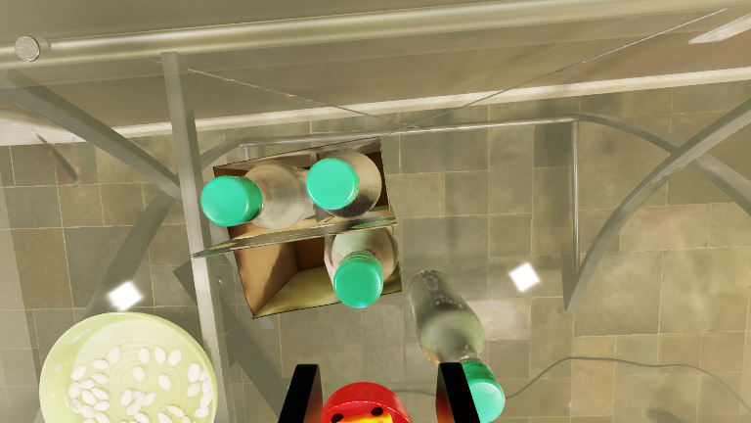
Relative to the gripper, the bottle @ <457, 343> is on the right.
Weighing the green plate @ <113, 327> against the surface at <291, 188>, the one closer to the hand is the surface at <291, 188>.
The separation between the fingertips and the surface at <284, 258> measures twenty centimetres.
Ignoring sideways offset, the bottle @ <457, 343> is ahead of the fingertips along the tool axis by eight centimetres.
